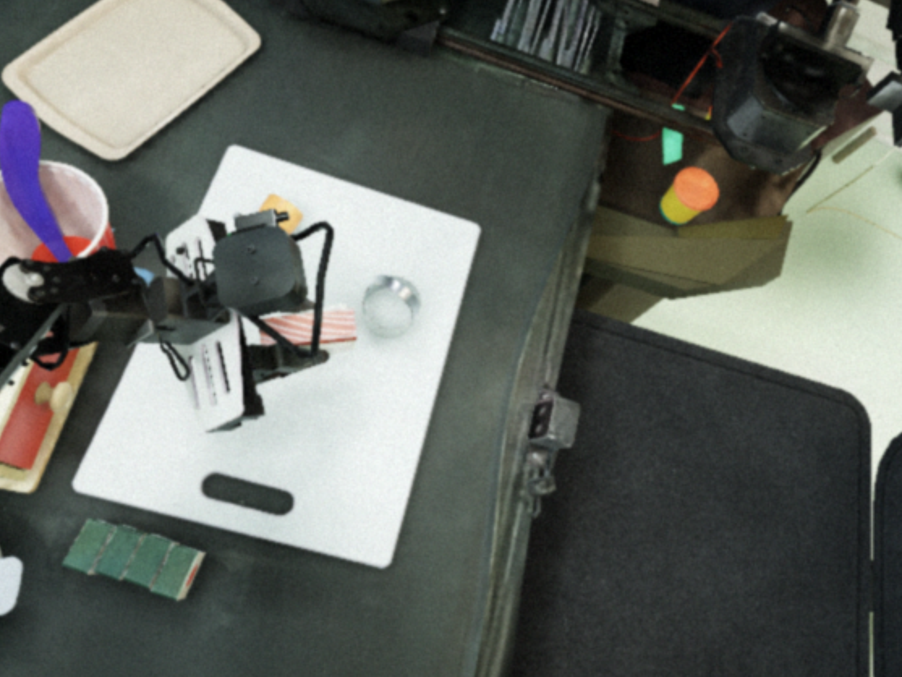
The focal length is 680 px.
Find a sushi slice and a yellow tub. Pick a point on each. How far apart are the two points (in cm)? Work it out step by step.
Sushi slice: pixel (119, 553), depth: about 53.6 cm
Yellow tub: pixel (674, 206), depth: about 98.1 cm
Difference across the image: about 64.8 cm
Depth difference = 98.1 - 53.6 = 44.5 cm
Straight-line distance = sqrt(difference across the image^2 + depth difference^2) = sqrt(64.8^2 + 44.5^2) = 78.6 cm
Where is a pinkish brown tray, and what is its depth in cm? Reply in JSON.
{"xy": [164, 20], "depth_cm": 74.1}
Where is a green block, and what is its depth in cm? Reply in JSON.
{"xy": [146, 559], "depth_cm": 53.9}
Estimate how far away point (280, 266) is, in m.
0.41
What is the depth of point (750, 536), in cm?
85.3
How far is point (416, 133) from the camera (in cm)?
77.5
